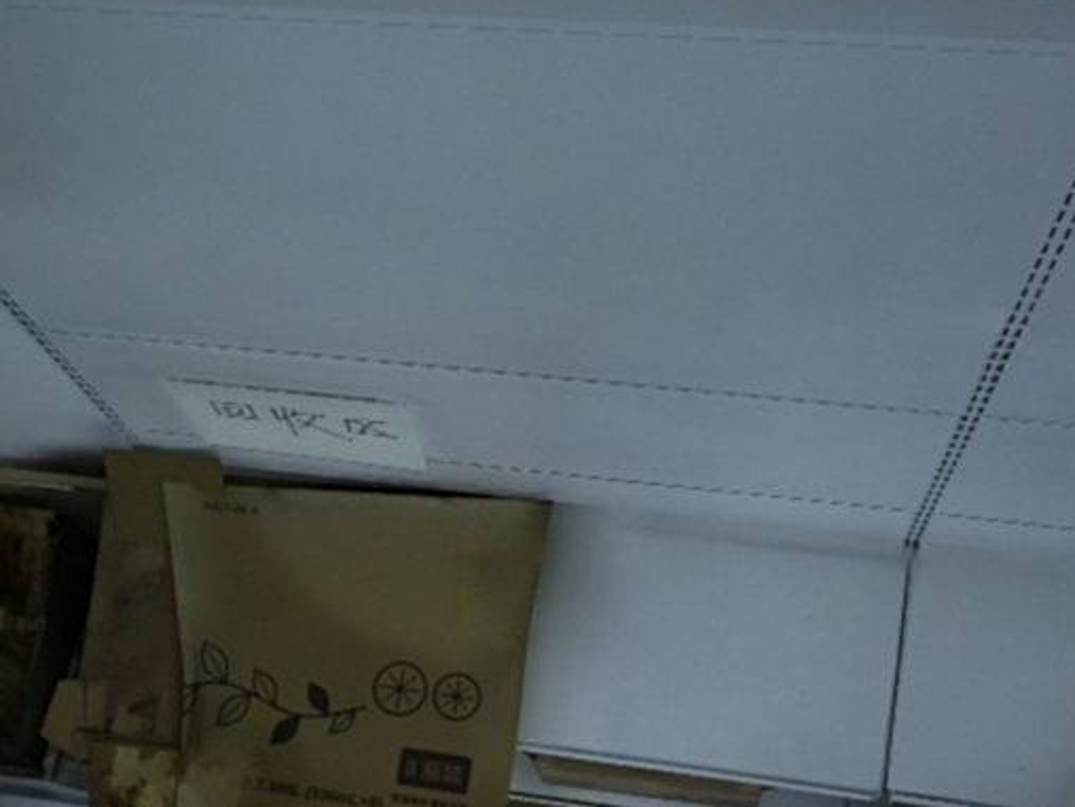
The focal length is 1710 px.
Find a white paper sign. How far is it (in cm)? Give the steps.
Pixel: (284, 418)
Edge pixels: (184, 410), (418, 439)
Apparent size = sqrt((418 - 184)**2 + (439 - 410)**2) = 236 px
True size ~ 26.3 cm
Distance from the camera = focal length * true size / apparent size = 1710 * 26.3 / 236 = 190.6 cm
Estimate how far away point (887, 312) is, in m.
1.346
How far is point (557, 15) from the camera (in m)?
1.029
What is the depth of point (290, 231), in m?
1.394
